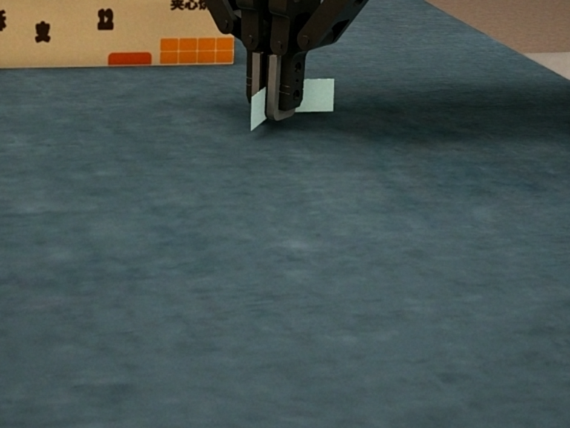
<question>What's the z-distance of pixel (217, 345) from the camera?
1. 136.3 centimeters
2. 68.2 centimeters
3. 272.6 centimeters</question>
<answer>2</answer>
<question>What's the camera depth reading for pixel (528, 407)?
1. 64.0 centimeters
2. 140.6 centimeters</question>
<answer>1</answer>
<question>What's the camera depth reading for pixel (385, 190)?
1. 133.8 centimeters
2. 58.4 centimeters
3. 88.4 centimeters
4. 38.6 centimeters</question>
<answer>3</answer>
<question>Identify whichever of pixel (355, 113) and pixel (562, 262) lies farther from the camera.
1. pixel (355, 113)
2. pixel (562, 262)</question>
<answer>1</answer>
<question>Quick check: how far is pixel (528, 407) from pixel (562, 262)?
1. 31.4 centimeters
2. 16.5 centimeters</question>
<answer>2</answer>
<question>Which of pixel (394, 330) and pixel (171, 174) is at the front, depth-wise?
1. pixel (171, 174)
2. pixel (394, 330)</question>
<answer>2</answer>
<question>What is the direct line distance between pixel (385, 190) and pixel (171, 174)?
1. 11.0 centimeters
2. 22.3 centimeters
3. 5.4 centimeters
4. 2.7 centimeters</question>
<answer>1</answer>
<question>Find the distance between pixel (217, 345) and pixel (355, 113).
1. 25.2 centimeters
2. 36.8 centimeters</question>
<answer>2</answer>
